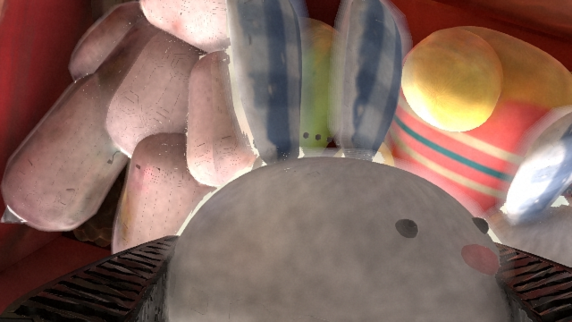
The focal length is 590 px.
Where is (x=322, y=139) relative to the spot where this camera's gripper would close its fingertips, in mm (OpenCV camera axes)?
(8, -31, 103)

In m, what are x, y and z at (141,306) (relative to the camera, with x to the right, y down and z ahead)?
(-0.028, 0.028, 0.115)

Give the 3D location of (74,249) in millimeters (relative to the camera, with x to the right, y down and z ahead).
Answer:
(-119, 50, 332)

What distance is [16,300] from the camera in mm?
118

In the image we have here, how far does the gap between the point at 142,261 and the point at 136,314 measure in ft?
0.08

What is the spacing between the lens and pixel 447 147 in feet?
0.78

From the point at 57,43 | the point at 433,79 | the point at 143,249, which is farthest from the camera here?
the point at 57,43

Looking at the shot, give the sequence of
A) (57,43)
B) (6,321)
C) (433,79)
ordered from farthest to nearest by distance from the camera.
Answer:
(57,43), (433,79), (6,321)

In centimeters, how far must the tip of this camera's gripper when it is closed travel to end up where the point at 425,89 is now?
7.3

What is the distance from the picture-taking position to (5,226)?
10.56 inches

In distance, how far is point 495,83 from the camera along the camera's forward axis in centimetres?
21.0

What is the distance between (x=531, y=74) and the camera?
22.9 cm

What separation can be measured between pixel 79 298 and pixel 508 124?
0.561 ft

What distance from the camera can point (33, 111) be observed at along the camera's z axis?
0.26 m

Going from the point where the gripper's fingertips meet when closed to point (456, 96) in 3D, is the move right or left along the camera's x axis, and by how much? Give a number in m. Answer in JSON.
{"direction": "right", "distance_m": 0.050}

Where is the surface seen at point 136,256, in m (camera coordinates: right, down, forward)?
(-0.035, 0.022, 0.139)

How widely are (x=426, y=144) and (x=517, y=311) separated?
13.1 centimetres

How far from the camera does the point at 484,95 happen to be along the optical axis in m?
0.20

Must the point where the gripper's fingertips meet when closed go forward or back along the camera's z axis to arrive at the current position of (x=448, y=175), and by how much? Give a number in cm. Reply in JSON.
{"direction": "forward", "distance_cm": 7.2}

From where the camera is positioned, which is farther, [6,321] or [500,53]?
[500,53]

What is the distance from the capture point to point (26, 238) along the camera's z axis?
29.7cm

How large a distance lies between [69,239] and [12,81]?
0.14m

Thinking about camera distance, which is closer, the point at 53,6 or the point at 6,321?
the point at 6,321

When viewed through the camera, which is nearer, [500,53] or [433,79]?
[433,79]

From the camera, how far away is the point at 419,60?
0.705 feet

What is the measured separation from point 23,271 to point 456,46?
0.23 metres

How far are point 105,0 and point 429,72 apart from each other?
6.34 inches
